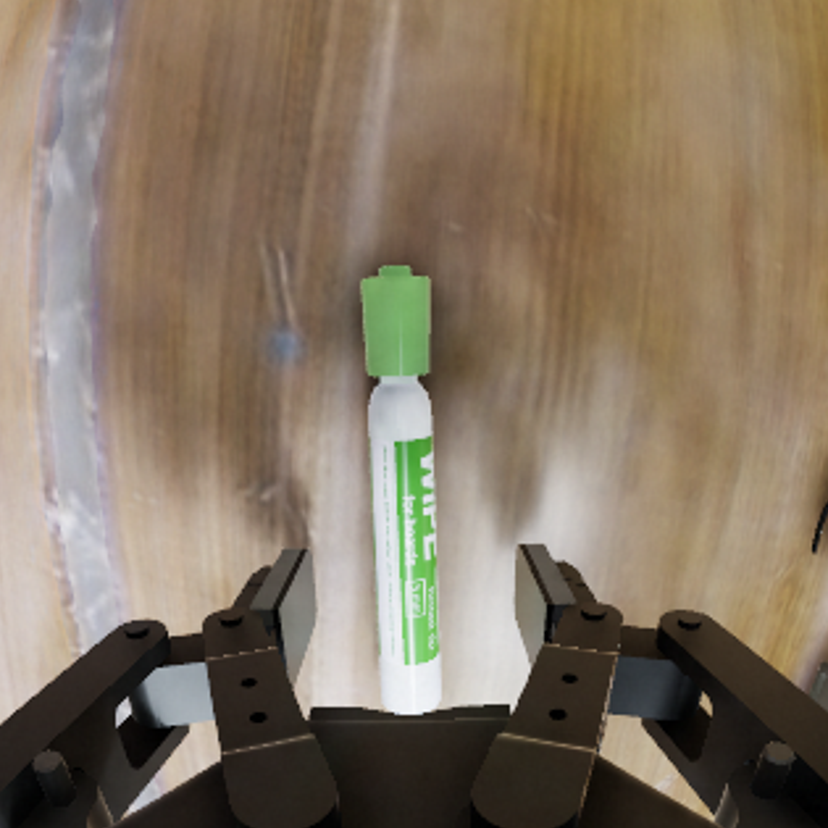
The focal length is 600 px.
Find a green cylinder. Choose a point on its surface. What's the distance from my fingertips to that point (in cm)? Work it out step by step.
Where the fingertips would meet: pixel (414, 585), depth ≈ 15.4 cm
Green cylinder: pixel (392, 335), depth ≈ 13.8 cm
Ahead = object depth − fingertip depth = 13.8 − 15.4 = -1.6 cm
Right of the fingertips ≈ -0.5 cm
Down from the fingertips ≈ -6.1 cm
Distance = √(ahead² + right² + down²) = √((-1.6)² + (-0.5)² + (-6.1)²) = 6.3 cm
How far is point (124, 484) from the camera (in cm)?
16.7
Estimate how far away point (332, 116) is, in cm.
13.7
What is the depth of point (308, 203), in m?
0.144
